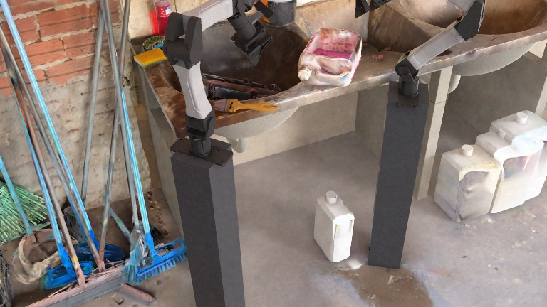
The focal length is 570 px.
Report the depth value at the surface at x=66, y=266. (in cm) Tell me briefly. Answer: The range from the camera to the surface at x=66, y=266 is 246 centimetres.
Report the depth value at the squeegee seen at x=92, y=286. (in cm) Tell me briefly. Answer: The range from the camera to the squeegee seen at x=92, y=286 is 240 centimetres.
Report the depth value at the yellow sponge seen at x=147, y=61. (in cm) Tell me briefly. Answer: The range from the camera to the yellow sponge seen at x=147, y=61 is 220 centimetres.
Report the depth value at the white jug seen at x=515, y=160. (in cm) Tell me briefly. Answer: The range from the camera to the white jug seen at x=515, y=160 is 257 centimetres.
